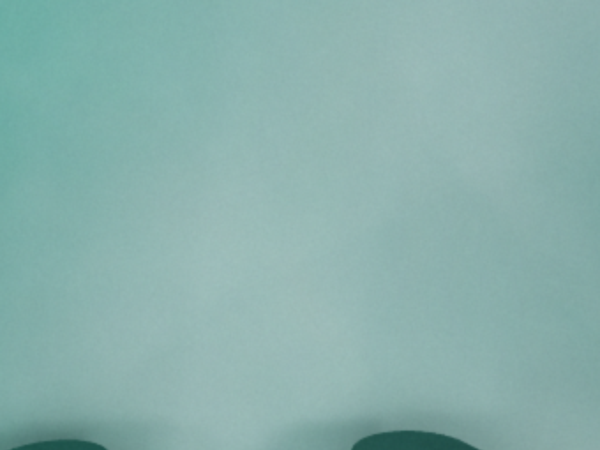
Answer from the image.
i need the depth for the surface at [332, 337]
0.171 metres.
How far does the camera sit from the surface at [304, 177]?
It's 0.182 metres away.
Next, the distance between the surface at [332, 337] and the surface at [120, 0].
Approximately 0.095 metres.
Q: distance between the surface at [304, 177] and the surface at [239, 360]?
Close to 0.043 metres.
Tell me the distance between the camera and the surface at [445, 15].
It's 0.196 metres away.
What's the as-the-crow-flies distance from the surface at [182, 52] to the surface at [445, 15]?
The distance is about 0.063 metres.
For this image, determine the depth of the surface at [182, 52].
0.190 metres from the camera.
